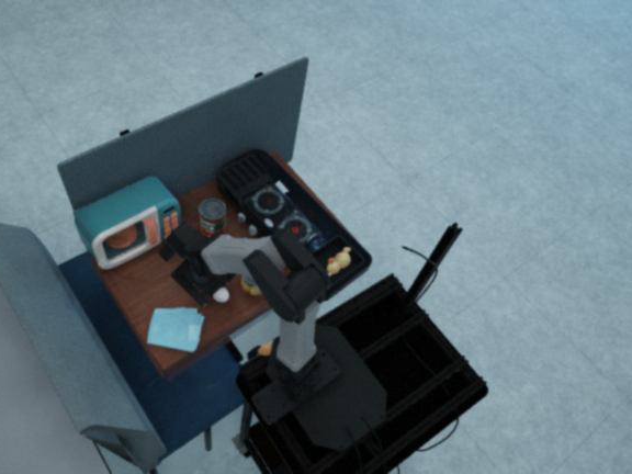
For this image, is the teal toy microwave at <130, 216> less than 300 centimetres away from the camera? yes
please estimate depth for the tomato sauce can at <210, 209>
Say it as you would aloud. one hundred thirty-six centimetres
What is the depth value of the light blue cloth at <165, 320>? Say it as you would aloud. one hundred twenty-five centimetres
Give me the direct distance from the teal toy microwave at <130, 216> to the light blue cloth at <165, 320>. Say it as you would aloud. twenty-five centimetres
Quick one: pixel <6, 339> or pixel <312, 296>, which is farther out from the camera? pixel <6, 339>
